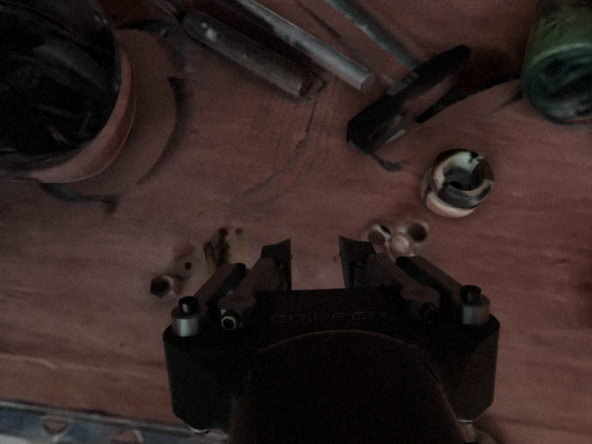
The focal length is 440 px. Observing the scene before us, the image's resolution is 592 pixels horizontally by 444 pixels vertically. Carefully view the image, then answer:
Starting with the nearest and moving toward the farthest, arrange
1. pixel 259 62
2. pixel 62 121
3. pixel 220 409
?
1. pixel 220 409
2. pixel 62 121
3. pixel 259 62

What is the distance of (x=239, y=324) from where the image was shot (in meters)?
0.12

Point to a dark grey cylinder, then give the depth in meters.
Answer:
(274, 64), 0.318 meters

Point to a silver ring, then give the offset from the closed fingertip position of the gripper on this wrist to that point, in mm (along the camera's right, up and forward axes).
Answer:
[434, 201], offset (77, 23, 38)

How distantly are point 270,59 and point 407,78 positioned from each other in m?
0.10

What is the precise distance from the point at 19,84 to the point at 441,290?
29.0cm

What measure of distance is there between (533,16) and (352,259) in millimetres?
268

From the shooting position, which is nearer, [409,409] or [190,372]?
[409,409]

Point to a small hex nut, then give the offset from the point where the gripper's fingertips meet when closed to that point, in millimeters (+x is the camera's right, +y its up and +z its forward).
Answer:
[160,282], offset (-89, -25, 21)

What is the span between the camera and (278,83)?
0.32 meters

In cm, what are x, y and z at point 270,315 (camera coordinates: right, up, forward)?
(-0.7, -2.7, 13.0)

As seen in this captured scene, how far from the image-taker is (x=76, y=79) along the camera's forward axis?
0.981 ft

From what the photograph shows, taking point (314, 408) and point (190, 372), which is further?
point (190, 372)

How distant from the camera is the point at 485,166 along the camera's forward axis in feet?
0.89

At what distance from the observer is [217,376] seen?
10.8 centimetres

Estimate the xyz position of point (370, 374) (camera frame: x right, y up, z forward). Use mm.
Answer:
(13, -27, 79)

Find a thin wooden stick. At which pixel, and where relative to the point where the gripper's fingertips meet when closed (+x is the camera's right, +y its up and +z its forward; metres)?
[210, 253], offset (-0.062, -0.009, 0.031)

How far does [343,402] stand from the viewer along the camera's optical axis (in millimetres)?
72

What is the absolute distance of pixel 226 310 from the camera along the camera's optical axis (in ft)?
0.40

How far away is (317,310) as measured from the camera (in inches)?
5.17

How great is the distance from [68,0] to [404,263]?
0.28 metres
